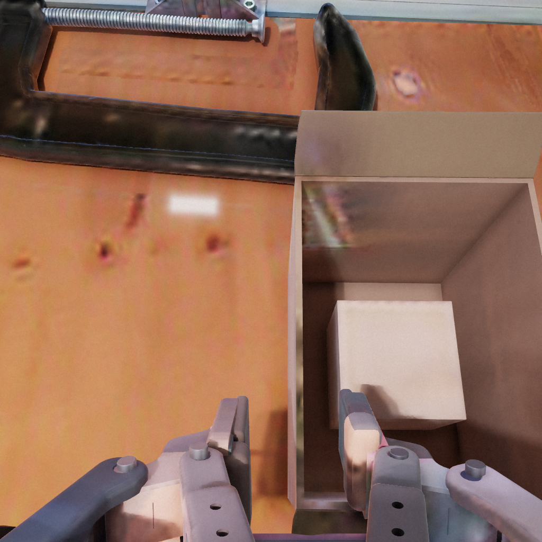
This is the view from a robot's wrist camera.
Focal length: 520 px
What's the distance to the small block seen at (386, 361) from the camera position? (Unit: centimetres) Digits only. 25.3
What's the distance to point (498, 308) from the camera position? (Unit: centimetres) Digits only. 24.4
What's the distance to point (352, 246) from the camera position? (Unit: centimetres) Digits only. 27.9
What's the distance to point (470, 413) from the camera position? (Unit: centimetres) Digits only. 27.8
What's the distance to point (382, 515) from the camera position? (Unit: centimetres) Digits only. 10.6
